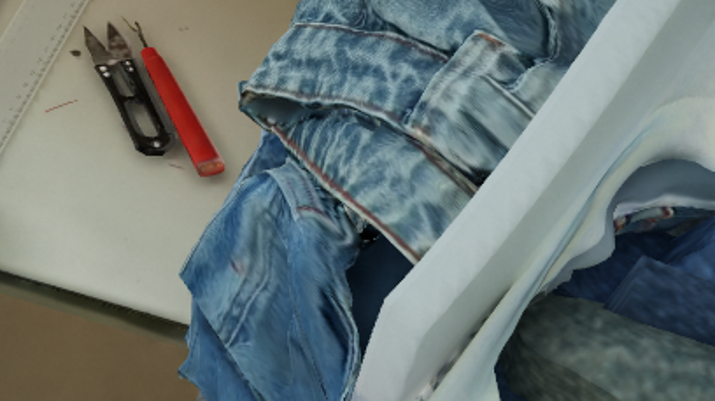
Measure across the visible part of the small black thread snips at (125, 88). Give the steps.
Actual size ≈ 2.2 cm
Edges: (110, 96), (145, 79)
Apparent size = √((145 − 110)² + (96 − 79)²) = 39 px
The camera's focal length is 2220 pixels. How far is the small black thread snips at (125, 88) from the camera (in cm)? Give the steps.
Distance = focal length × actual size / apparent size = 2220 × 2.2 / 39 = 125.2 cm
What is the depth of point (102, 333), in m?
1.623
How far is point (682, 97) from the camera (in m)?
0.867
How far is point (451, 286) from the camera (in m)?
0.803
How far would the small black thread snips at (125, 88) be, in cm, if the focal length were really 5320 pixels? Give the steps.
Distance = focal length × actual size / apparent size = 5320 × 2.2 / 39 = 300.1 cm
